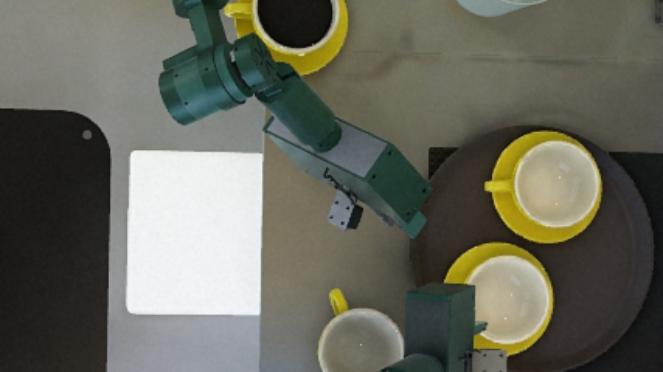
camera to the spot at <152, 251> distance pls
211 cm
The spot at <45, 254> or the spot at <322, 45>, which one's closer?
the spot at <322, 45>
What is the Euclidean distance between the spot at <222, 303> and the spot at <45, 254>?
33 cm
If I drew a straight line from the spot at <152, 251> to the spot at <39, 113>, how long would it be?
34 cm
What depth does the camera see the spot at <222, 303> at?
212 cm
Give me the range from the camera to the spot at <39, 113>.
235 cm
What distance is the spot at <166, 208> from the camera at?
212 cm
